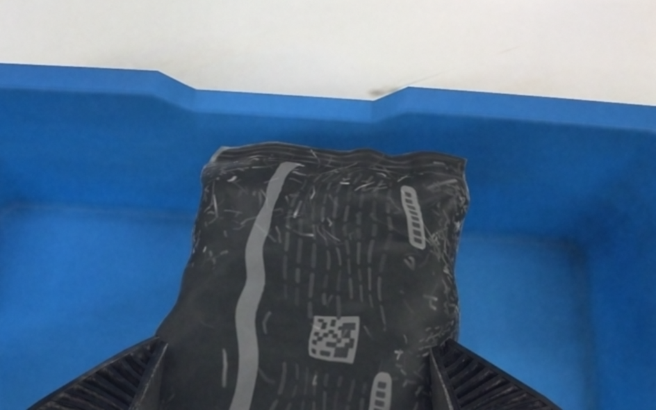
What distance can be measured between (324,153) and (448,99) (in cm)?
6.0

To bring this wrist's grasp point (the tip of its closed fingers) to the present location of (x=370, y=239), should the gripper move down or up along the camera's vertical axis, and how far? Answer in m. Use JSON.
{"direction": "up", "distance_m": 0.034}

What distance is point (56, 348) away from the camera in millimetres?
265

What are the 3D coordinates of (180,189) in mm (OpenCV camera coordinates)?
(-64, -7, 271)

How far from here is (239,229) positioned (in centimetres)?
17.0

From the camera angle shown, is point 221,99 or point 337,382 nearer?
point 337,382

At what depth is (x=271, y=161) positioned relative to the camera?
18.9 cm

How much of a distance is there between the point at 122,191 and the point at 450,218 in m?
0.167

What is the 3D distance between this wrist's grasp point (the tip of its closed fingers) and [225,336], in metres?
0.026

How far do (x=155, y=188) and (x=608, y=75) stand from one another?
0.757ft

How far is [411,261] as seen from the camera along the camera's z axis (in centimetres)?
15.9

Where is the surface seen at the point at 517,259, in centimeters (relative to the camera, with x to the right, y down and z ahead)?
(8.5, 2.4, 27.9)

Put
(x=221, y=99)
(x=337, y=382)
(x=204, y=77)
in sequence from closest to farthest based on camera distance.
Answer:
(x=337, y=382), (x=221, y=99), (x=204, y=77)

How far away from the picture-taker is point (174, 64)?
1.055ft

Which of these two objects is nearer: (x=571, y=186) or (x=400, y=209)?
(x=400, y=209)

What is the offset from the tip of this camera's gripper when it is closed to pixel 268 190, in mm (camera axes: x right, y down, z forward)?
(-10, -47, 3)

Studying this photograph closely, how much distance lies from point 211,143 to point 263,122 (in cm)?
2.5

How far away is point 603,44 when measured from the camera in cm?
32.5

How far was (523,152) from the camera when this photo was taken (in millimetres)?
233

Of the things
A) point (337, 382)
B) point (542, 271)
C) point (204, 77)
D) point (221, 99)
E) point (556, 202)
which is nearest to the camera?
point (337, 382)

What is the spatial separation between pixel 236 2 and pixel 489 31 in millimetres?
136

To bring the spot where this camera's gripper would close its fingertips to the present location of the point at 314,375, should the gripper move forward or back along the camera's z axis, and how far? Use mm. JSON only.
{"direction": "back", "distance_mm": 19}

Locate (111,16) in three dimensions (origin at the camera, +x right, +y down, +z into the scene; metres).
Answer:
(-0.116, -0.101, 0.333)

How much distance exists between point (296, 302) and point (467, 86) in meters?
0.194

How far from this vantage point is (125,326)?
268mm

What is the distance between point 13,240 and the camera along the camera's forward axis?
283mm

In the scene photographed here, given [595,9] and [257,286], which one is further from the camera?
[595,9]
